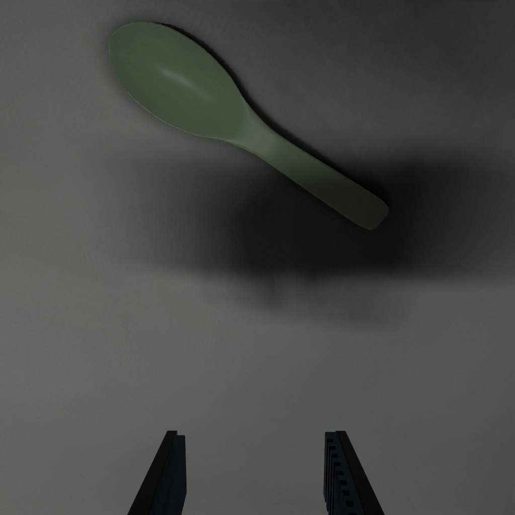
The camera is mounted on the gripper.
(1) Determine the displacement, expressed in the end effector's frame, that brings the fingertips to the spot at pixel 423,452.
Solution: Right 0.136 m / down 0.113 m / forward 0.170 m.
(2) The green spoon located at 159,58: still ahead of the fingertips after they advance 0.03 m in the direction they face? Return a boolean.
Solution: True
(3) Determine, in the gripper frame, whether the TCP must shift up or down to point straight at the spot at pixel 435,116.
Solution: Up.
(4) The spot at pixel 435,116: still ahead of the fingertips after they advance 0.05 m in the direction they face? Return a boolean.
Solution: True
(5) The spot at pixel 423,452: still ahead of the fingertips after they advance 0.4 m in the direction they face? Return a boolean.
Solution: False
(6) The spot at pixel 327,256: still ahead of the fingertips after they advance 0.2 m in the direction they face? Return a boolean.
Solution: False
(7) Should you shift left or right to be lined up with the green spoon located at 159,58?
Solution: Left.
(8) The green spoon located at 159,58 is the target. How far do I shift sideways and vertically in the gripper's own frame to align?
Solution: Left 0.043 m / up 0.153 m.
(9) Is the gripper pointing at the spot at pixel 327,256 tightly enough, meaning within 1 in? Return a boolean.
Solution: False
